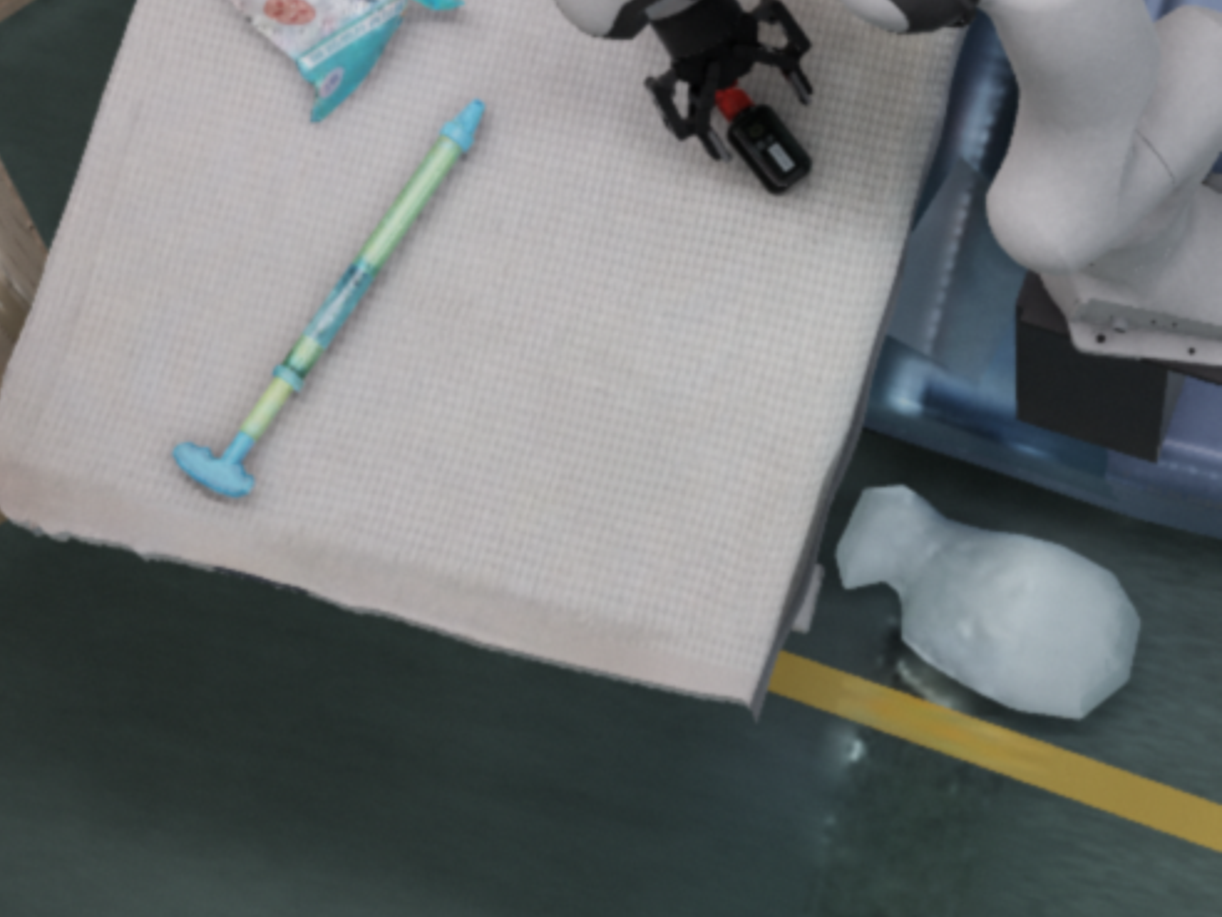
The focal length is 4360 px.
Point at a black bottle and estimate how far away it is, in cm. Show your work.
Pixel: (763, 160)
Edges: (740, 112), (798, 186)
Size in the image = sqrt((798 - 740)**2 + (186 - 112)**2) = 94 px
Physical size ~ 8.6 cm
Distance = focal length * physical size / size in the image = 4360 * 8.6 / 94 = 398.9 cm
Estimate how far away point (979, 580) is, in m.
4.370
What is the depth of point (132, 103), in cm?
399.2
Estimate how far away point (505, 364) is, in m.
3.879
